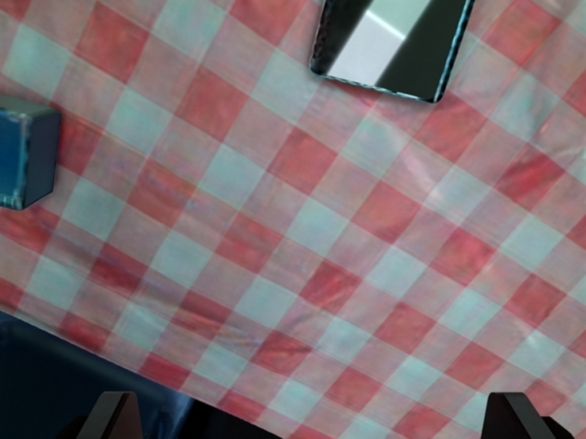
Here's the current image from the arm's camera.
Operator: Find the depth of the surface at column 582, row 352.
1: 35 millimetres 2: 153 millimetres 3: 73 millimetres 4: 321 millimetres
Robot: 4
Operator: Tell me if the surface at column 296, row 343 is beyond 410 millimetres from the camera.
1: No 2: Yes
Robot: 1
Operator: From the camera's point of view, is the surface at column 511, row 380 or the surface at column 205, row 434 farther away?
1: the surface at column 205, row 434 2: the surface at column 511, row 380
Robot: 1
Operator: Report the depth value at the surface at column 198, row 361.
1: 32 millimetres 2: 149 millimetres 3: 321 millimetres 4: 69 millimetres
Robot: 3
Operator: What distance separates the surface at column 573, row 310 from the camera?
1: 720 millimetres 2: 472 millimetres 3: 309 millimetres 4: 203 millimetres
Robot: 3
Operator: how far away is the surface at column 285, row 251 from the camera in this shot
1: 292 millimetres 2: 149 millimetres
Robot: 1
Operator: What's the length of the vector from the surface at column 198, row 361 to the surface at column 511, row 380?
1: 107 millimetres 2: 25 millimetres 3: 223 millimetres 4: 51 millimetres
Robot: 3
